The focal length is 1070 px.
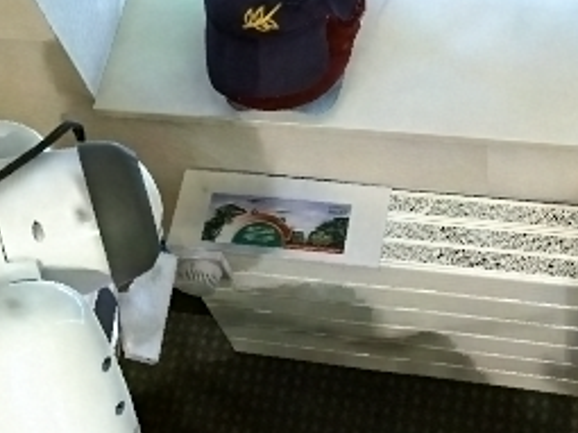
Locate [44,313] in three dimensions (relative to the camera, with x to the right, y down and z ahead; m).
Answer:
(-0.148, 0.059, 0.638)

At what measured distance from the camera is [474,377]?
5.799ft

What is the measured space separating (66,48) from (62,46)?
0.011m

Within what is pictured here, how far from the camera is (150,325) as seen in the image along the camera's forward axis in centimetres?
123.0

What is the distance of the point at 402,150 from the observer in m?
1.397

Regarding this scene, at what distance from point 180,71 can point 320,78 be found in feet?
0.679

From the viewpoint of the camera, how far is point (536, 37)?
4.438 ft

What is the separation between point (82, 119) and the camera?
148.8 cm

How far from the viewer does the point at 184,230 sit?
1.508 meters

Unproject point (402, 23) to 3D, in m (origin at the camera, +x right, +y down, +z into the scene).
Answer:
(0.147, -0.251, 1.398)

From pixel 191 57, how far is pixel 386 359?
0.632 meters

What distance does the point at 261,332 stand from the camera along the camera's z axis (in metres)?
1.764

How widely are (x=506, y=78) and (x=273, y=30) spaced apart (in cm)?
29.5

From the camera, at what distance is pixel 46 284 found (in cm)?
66.7
